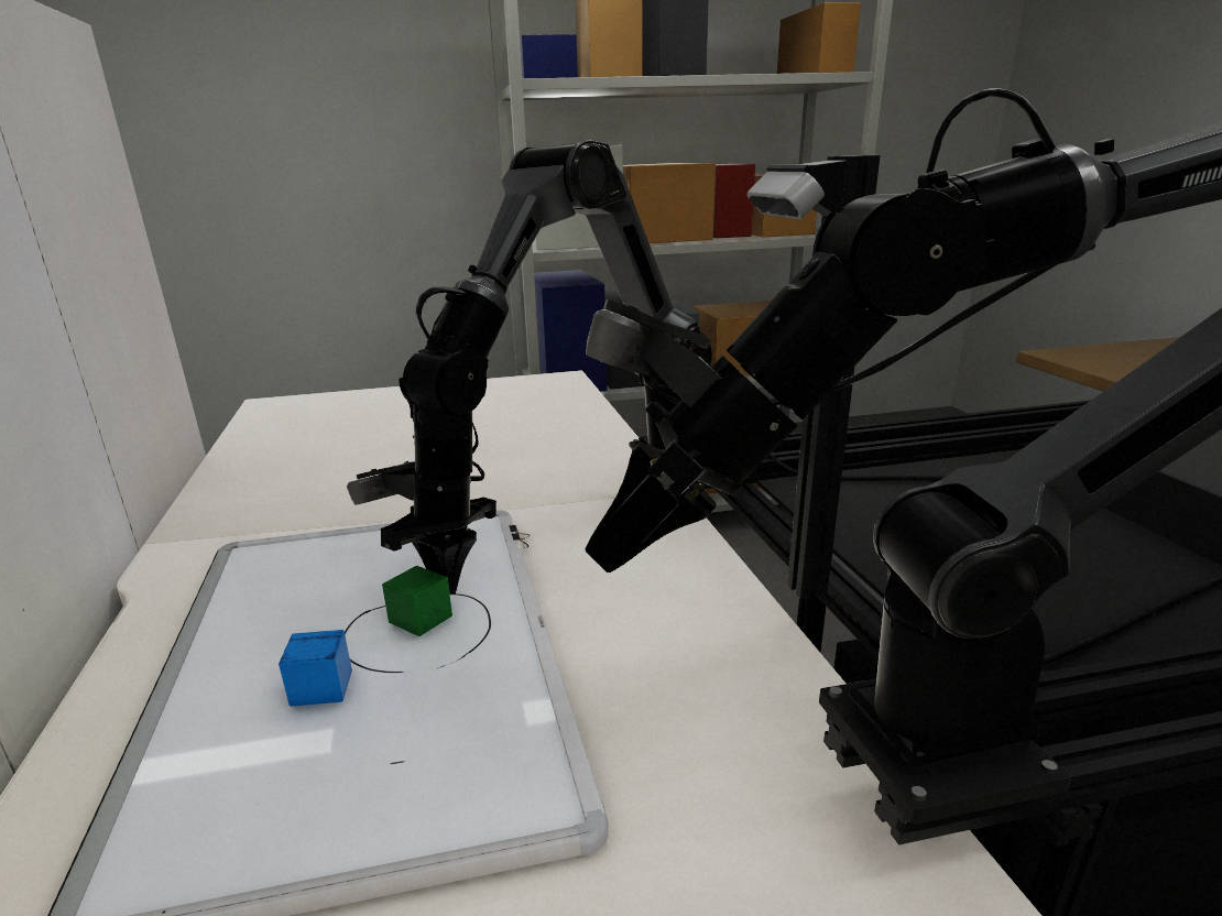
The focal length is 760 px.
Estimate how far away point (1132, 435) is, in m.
0.426
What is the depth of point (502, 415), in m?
1.491
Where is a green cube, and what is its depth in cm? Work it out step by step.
Location: (426, 602)
Edges: (412, 568), (423, 634)
Apparent size = √((423 - 412)² + (634 - 568)²) = 67 px
Real size ≈ 7.2 cm
Distance from the camera = focal length · real size / apparent size = 760 · 7.2 / 67 = 81.7 cm
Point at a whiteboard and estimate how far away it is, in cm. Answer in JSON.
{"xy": [393, 764], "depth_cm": 61.6}
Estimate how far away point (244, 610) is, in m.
0.839
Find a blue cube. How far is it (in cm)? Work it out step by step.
Location: (303, 677)
Edges: (312, 631), (318, 704)
Apparent size = √((318 - 312)² + (704 - 631)²) = 73 px
Real size ≈ 6.6 cm
Distance from the camera = focal length · real size / apparent size = 760 · 6.6 / 73 = 68.7 cm
